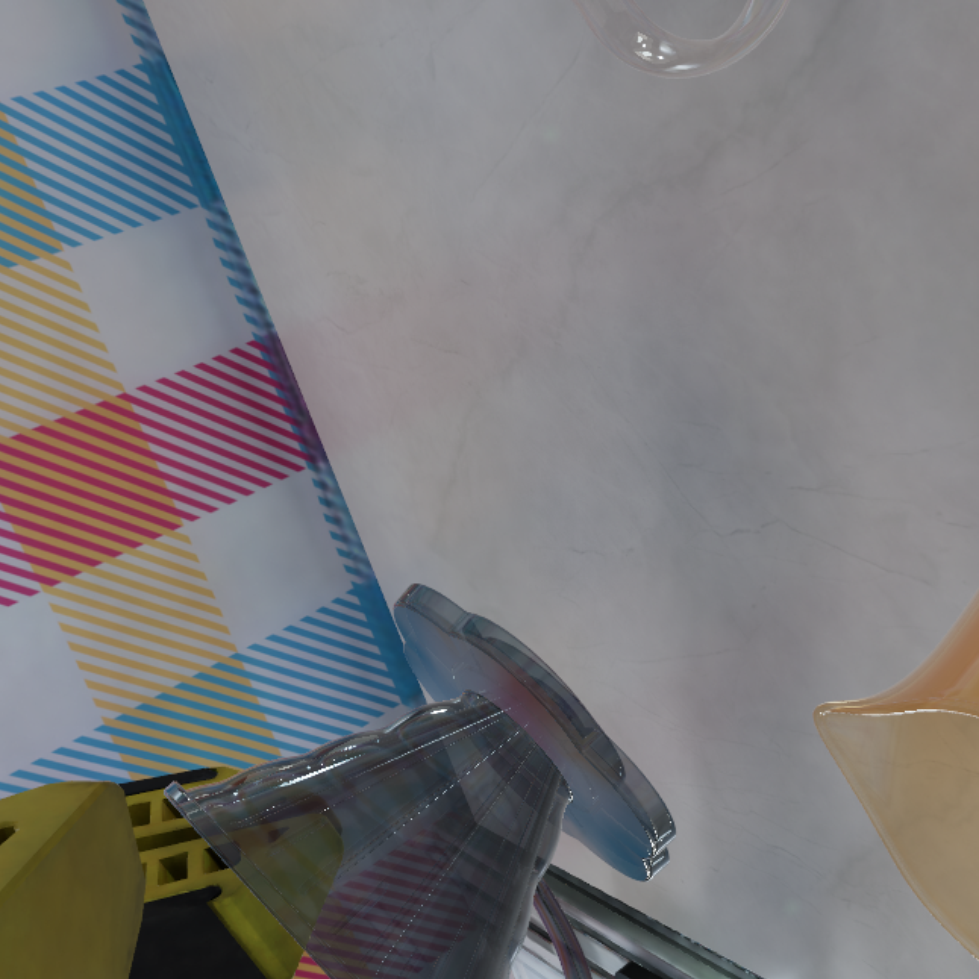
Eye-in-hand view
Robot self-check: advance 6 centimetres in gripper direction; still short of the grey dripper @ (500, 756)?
yes
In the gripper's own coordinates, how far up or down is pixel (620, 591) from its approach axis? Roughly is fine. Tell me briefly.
It's 23 centimetres down in the gripper's frame.
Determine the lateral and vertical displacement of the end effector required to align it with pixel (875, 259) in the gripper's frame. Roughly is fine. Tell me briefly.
Shift 8 centimetres to the right and 5 centimetres down.
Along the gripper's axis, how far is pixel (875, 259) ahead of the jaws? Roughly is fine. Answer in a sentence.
Depth-wise, along the approach, pixel (875, 259) lies in front of the fingers by 24 centimetres.
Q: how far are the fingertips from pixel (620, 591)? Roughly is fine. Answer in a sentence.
Distance from the claw tips to pixel (620, 591) is estimated at 41 centimetres.
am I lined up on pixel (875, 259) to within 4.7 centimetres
no
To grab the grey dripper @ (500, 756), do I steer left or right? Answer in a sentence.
From the hand's current position, the grey dripper @ (500, 756) is to the left.
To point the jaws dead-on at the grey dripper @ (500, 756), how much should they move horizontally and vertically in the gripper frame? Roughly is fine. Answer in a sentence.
It's 2 centimetres to the left and 14 centimetres down in the gripper's frame.
